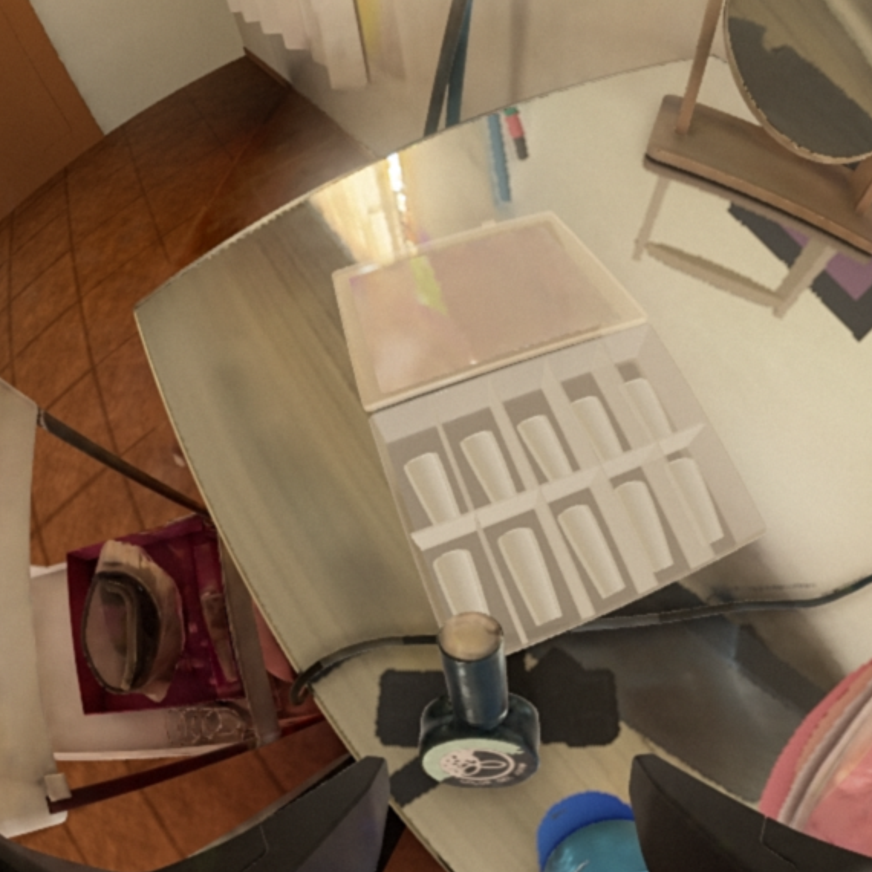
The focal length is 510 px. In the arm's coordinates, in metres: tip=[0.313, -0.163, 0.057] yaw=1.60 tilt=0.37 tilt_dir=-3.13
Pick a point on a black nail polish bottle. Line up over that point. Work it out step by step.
Black nail polish bottle: at (467, 753)
Going straight down, the gripper lands at: (503, 725)
Offset right in the picture ≈ -0.012 m
Offset up in the picture ≈ -0.011 m
Picture right, in the arm's axes = (cos(yaw), sin(yaw)) = (cos(1.60), sin(1.60)) = (-0.029, 1.000)
Picture up, in the arm's axes = (-sin(yaw), cos(yaw)) = (-1.000, -0.029)
Move = offset right × picture right + offset up × picture up = -0.012 × (-0.029, 1.000) + (-0.011) × (-1.000, -0.029) = (0.011, -0.012) m
Goal = tip + move = (0.313, -0.163) + (0.011, -0.012) = (0.324, -0.175) m
Distance to move = √(0.011² + (-0.012)²) = 0.016 m
Lined up already (within 0.02 m)? 0.016 < 0.02, so yes
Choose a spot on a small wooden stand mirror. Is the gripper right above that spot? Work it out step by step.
Small wooden stand mirror: at (794, 11)
Going straight down, the gripper lands at: (503, 725)
Offset right in the picture ≈ 0.182 m
Offset up in the picture ≈ 0.353 m
Picture right, in the arm's axes = (cos(yaw), sin(yaw)) = (cos(1.60), sin(1.60)) = (-0.029, 1.000)
Picture up, in the arm's axes = (-sin(yaw), cos(yaw)) = (-1.000, -0.029)
Move = offset right × picture right + offset up × picture up = 0.182 × (-0.029, 1.000) + 0.353 × (-1.000, -0.029) = (-0.358, 0.172) m
Goal = tip + move = (0.313, -0.163) + (-0.358, 0.172) = (-0.045, 0.009) m
Distance to move = √((-0.358)² + 0.172²) = 0.397 m
Lined up (within 0.02 m)? 0.397 ≥ 0.02, so no
